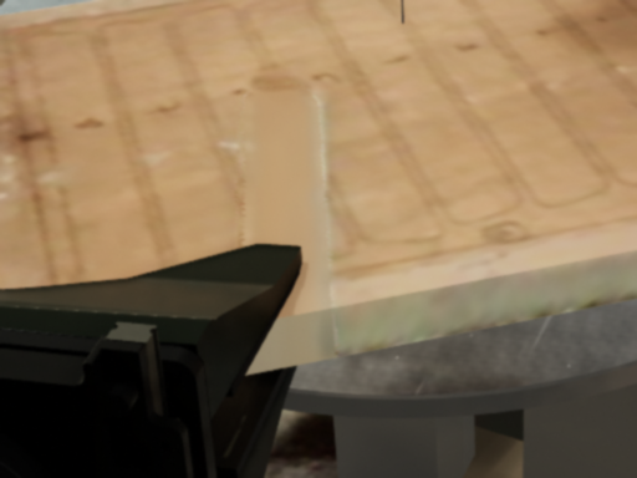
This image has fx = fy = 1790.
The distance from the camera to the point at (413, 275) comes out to 44.7cm.
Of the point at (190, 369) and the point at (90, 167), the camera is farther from the point at (90, 167).
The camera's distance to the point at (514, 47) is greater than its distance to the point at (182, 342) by 18.1cm.
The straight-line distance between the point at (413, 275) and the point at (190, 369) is 9.0cm.
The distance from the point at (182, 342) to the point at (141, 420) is 1.9cm.
